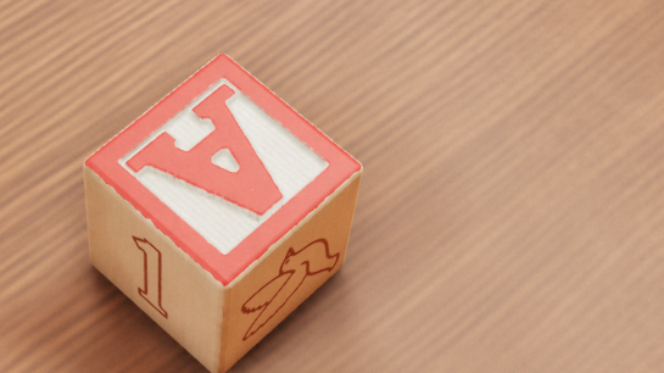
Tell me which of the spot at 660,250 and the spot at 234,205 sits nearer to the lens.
The spot at 234,205 is the nearer one.
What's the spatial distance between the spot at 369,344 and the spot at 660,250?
Around 5.3cm.
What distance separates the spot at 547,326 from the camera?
Around 25.4cm.
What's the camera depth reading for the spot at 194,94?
Maybe 23.5cm.
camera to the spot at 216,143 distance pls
Its depth is about 23.0cm.
